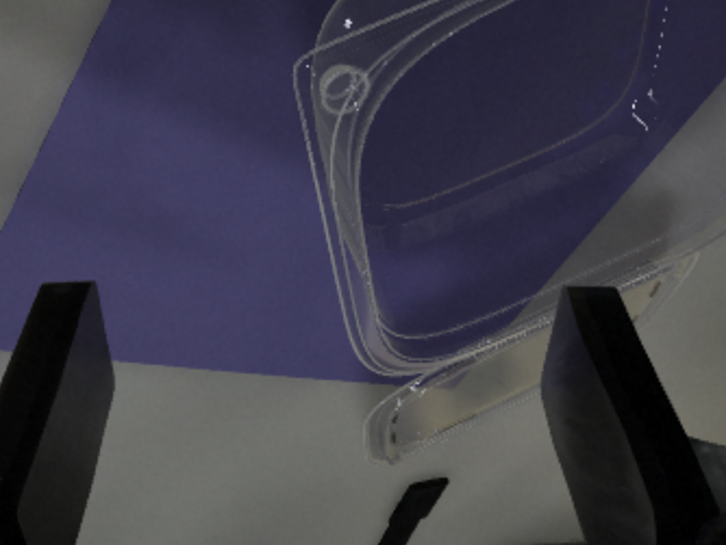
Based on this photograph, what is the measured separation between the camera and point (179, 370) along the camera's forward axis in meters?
0.349

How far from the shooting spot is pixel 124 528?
41.4 cm

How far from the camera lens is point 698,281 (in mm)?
494

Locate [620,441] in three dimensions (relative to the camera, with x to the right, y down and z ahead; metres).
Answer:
(0.029, 0.019, 0.097)

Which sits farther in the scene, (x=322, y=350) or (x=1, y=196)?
(x=322, y=350)

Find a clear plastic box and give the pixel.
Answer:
(496,31)

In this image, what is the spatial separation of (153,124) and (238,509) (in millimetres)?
257

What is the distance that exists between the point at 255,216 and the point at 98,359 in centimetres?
19.2

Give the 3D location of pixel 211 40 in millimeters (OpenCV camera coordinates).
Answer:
(-46, -70, 246)

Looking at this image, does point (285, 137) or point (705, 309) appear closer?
point (285, 137)

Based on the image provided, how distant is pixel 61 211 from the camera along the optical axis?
0.265 meters

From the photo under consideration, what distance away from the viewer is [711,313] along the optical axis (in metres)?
0.530

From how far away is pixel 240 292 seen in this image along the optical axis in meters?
0.328

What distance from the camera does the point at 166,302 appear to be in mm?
314

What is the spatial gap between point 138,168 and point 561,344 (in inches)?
7.35

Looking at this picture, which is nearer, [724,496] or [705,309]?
[724,496]

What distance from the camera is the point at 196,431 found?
38.4cm

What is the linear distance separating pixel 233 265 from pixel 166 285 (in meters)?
0.027
